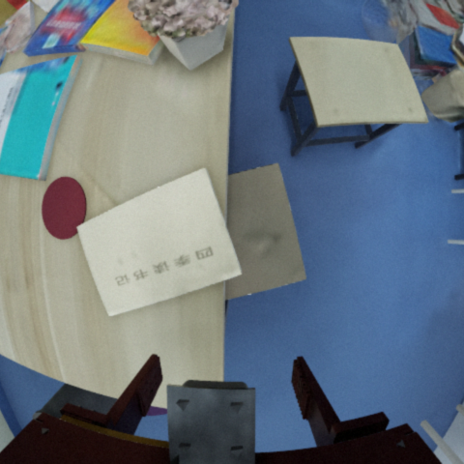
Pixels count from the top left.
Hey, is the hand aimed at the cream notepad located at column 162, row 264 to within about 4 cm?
no
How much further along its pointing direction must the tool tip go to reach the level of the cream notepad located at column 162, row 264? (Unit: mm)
The cream notepad located at column 162, row 264: 125 mm.
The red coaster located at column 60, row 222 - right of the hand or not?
no
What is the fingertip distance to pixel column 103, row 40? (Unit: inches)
roughly 17.3 in
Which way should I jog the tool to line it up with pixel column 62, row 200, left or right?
Going by the photo, left.
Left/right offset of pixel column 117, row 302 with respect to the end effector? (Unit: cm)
Roughly 14.4 cm to the left.
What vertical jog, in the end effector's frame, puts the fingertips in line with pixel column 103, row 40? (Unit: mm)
It's 376 mm up.
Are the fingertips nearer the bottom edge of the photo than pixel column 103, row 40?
Yes.
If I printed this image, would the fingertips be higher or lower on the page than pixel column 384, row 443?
The fingertips are higher in the image.
